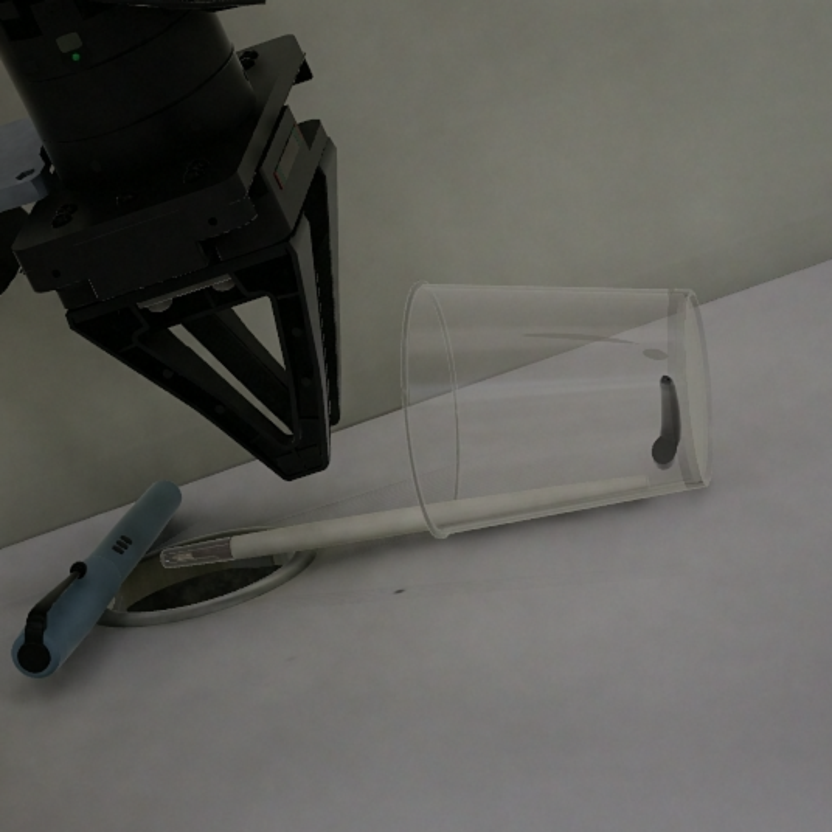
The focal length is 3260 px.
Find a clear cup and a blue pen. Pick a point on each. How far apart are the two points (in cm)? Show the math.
Clear cup: at (495, 368), depth ≈ 87.5 cm
Blue pen: at (135, 544), depth ≈ 93.9 cm
Offset in the image plane ≈ 11.6 cm
Depth offset = 93.9 − 87.5 = 6.4 cm
Straight-line distance = √(offset in the image plane² + depth offset²) = √(11.6² + 6.4²) = 13.2 cm
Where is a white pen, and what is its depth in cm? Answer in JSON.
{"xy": [283, 542], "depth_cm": 92.0}
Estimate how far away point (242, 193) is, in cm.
83.1
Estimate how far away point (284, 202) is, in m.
0.853
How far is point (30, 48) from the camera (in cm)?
84.0
